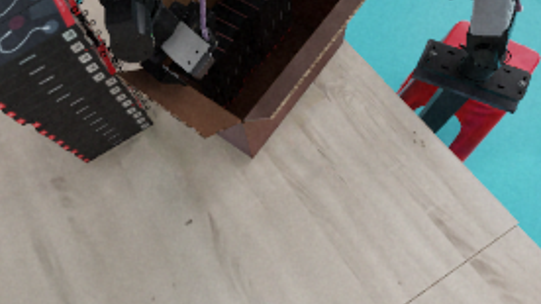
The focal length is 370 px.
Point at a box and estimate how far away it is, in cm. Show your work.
Position in the image: (46, 36)
Endpoints: (7, 19), (32, 64)
Size in the image = sqrt((32 - 7)**2 + (64 - 19)**2) = 51 px
Actual size ~ 8.1 cm
Distance = focal length * actual size / size in the image = 370 * 8.1 / 51 = 58.8 cm
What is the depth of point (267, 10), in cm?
76.0
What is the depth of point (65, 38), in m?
0.56
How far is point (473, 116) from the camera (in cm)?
112.5
